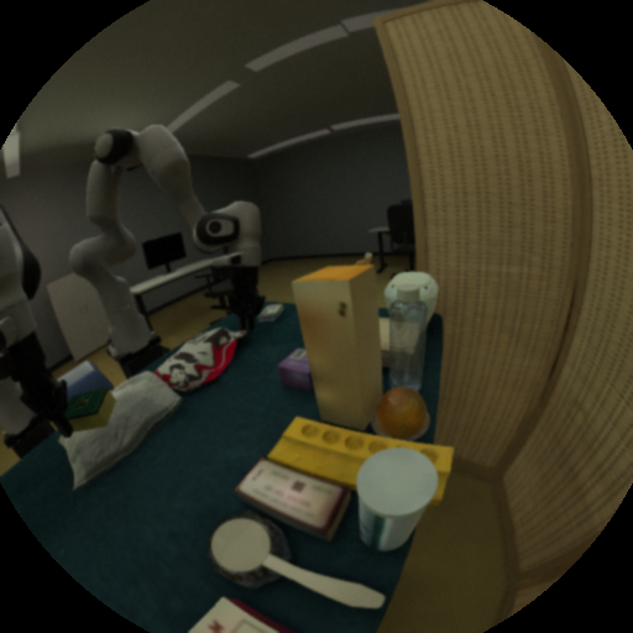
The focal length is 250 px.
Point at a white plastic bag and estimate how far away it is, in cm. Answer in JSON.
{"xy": [120, 437], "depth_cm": 29.2}
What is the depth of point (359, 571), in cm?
14.2
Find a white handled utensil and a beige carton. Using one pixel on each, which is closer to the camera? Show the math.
White handled utensil: at (245, 552), depth ≈ 15.0 cm
Beige carton: at (351, 299), depth ≈ 25.0 cm
Compare the depths: 15.0 < 25.0
Closer to the camera: white handled utensil
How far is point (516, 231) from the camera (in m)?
0.440
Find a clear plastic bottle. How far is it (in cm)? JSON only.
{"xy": [402, 364], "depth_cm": 34.5}
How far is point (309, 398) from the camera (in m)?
0.407
